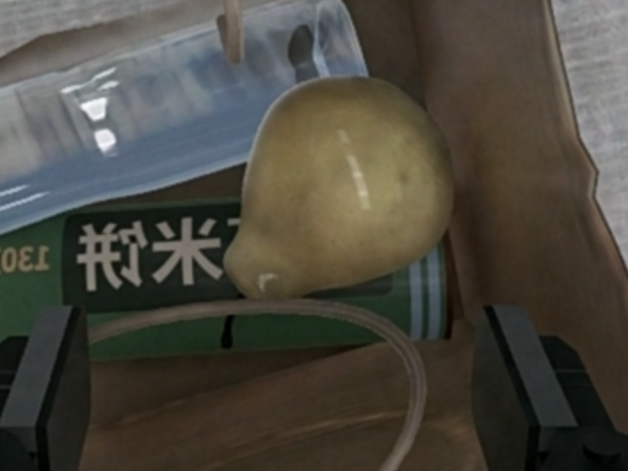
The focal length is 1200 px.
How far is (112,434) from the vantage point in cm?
50.7

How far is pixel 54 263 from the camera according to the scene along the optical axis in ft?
1.530

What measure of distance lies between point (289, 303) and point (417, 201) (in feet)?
0.533

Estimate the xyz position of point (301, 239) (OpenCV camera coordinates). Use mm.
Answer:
(-4, 1, 418)

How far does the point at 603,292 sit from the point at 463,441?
94 mm

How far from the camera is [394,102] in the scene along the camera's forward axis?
0.420 meters

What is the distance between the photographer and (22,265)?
46.6 centimetres

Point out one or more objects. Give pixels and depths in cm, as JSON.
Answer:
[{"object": "yellow pear", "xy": [344, 207], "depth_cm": 40.9}]

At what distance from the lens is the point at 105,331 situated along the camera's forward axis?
25.9 cm

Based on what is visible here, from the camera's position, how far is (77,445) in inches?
7.39

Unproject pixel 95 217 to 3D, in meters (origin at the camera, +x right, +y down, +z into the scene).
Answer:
(-0.088, -0.007, 0.480)

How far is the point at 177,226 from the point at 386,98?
0.105 m

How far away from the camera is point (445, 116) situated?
0.473 m

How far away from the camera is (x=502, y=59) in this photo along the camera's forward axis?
1.069 ft

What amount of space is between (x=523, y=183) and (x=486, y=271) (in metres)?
0.112

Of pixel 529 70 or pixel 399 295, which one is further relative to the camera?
pixel 399 295
